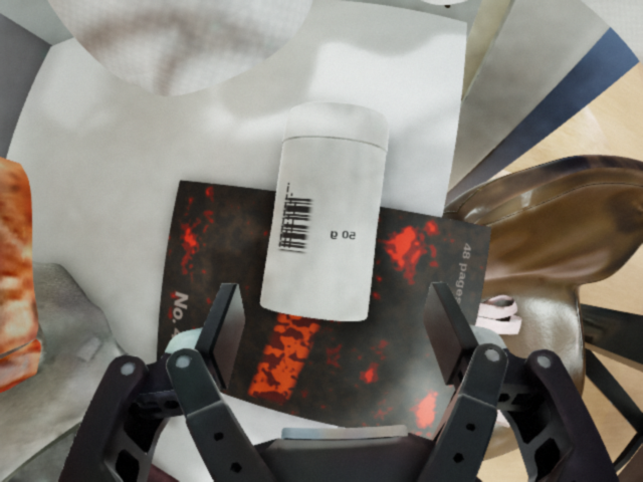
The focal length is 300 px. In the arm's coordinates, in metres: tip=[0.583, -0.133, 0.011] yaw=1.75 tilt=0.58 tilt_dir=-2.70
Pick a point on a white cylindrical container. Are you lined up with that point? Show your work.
White cylindrical container: at (332, 219)
Spot straight below the gripper: (337, 285)
Gap right in the picture ≈ -0.003 m
Gap up in the picture ≈ 0.031 m
Picture right, in the arm's axes = (cos(yaw), sin(yaw)) = (cos(1.75), sin(1.75)) = (-0.178, 0.984)
Picture up, in the arm's axes = (-sin(yaw), cos(yaw)) = (-0.984, -0.178)
Move = gap right × picture right + gap up × picture up = -0.003 × (-0.178, 0.984) + 0.031 × (-0.984, -0.178) = (-0.030, -0.008) m
New position = tip + move = (0.583, -0.133) + (-0.030, -0.008) = (0.553, -0.141) m
Distance to move = √((-0.030)² + (-0.008)²) = 0.031 m
Lined up (within 0.02 m)? 0.031 ≥ 0.02, so no
